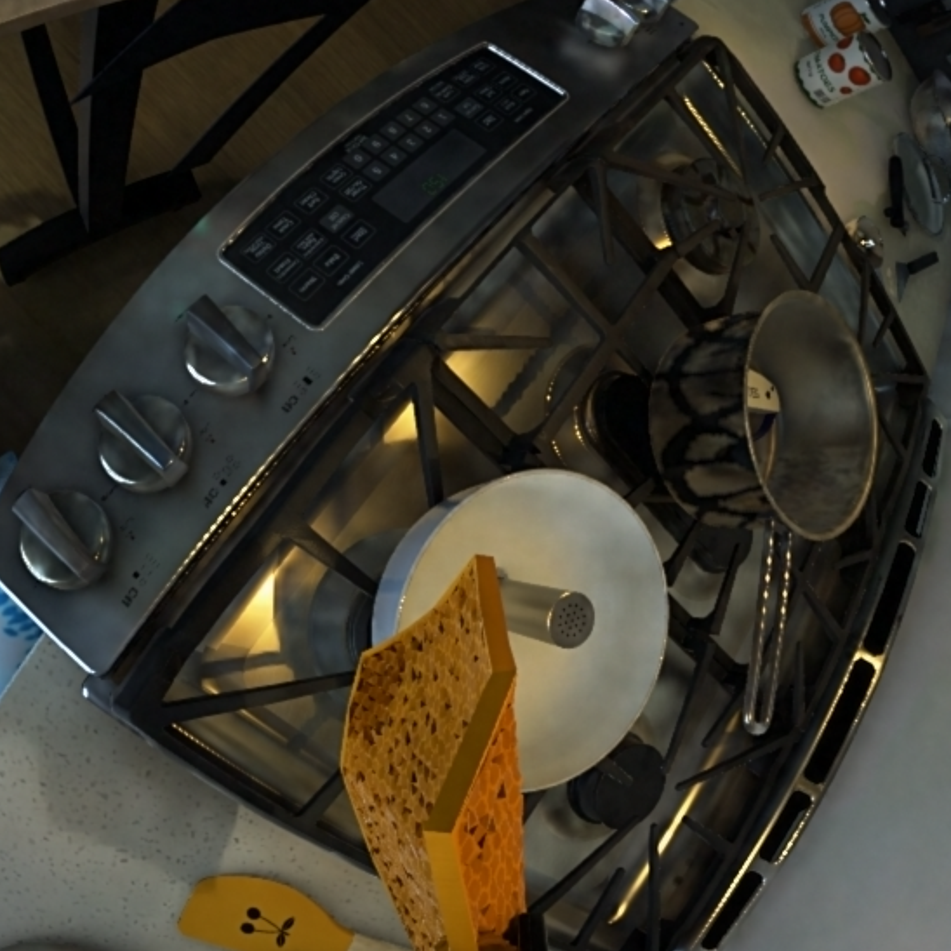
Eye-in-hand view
### How far forward must the end effector still travel before its fingertips draw level with the range knob located at (138, 435)? [m] Use a full sentence.
In the pointing direction, the distance still to close between the jaws and the range knob located at (138, 435) is 0.160 metres.

### sideways and vertical correction to aim the gripper at the range knob located at (138, 435)? [m] Use a full sentence.
In the wrist camera view, aligning the jaws with the range knob located at (138, 435) takes a move of 0.181 metres left and 0.142 metres up.

